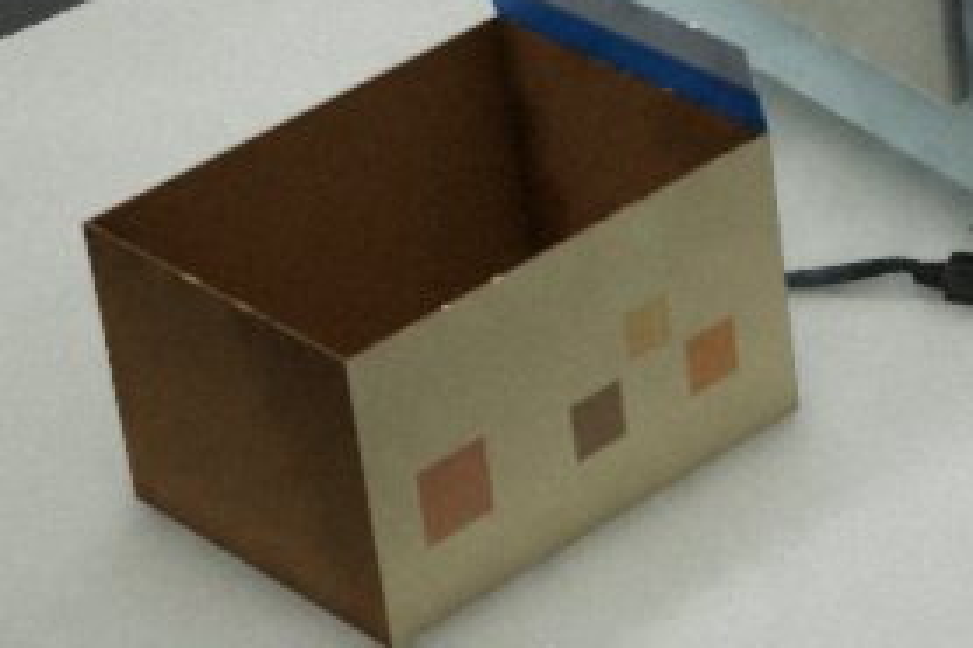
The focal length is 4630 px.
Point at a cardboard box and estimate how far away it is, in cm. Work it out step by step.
Location: (463, 404)
Opposite edges: (129, 475), (759, 98)
Size in the image = √((759 - 129)² + (475 - 98)²) = 734 px
Physical size ≈ 35.6 cm
Depth = focal length × physical size / size in the image = 4630 × 35.6 / 734 = 224.6 cm
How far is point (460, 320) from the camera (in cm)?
210.2
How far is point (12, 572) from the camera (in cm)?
222.0
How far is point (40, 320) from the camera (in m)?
2.419
